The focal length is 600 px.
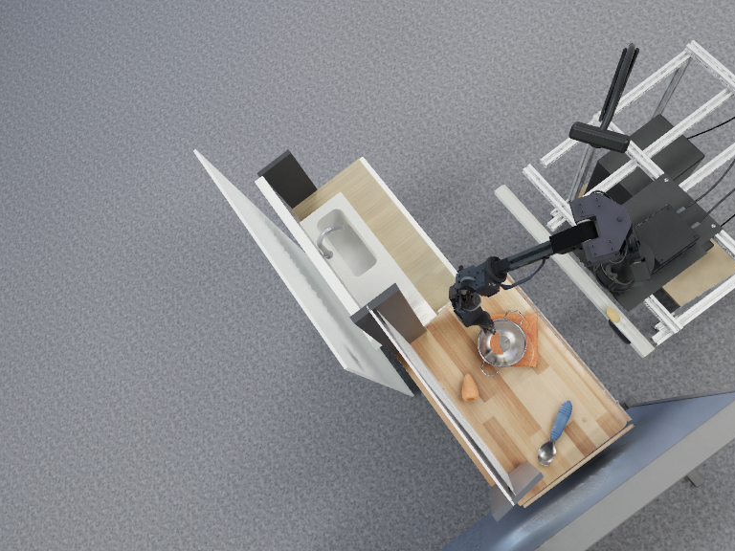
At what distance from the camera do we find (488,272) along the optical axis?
1.011 meters

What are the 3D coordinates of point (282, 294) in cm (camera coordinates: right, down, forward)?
(-28.4, 6.3, 200.7)

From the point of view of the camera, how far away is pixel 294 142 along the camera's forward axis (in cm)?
214.0

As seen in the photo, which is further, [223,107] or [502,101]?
[223,107]

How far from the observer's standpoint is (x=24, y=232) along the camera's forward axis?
2.271 meters

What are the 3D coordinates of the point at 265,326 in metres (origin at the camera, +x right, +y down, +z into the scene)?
(-0.339, 0.170, 1.991)

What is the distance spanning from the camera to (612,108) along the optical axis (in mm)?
937

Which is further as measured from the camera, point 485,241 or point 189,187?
point 189,187

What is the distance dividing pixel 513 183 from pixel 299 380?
94.1cm

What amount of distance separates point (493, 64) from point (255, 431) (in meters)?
1.466

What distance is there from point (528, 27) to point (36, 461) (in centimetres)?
224.5

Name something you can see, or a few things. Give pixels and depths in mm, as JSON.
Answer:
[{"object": "spoon", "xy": [546, 453], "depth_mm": 1174}, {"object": "silver wok style pan", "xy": [512, 345], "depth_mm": 1228}]

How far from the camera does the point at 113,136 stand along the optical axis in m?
2.300

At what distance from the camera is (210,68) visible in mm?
2289

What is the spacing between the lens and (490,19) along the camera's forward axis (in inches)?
82.93

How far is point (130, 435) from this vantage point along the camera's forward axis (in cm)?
199.0

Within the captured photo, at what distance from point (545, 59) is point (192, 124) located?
1283mm

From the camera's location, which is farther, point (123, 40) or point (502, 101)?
point (123, 40)
